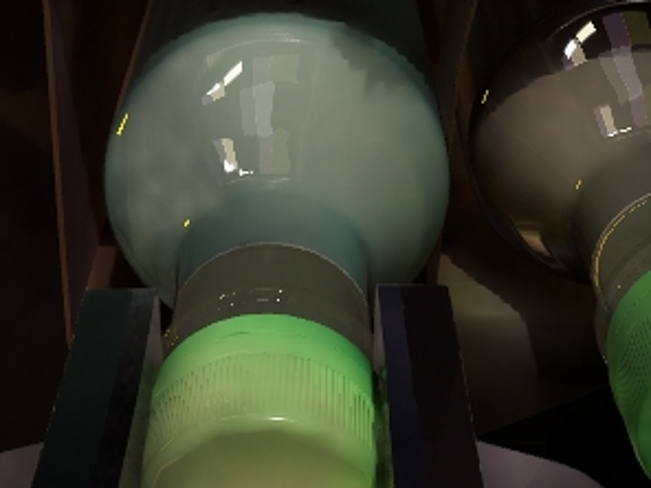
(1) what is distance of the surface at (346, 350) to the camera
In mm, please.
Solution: It's 135 mm away.
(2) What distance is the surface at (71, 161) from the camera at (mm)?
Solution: Somewhere near 196 mm.
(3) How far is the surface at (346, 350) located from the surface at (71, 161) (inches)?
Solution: That's roughly 3.0 in.
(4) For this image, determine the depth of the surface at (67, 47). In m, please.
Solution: Depth: 0.188 m.
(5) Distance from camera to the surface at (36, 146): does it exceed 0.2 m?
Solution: yes
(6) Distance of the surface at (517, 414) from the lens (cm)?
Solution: That's 18.4 cm.
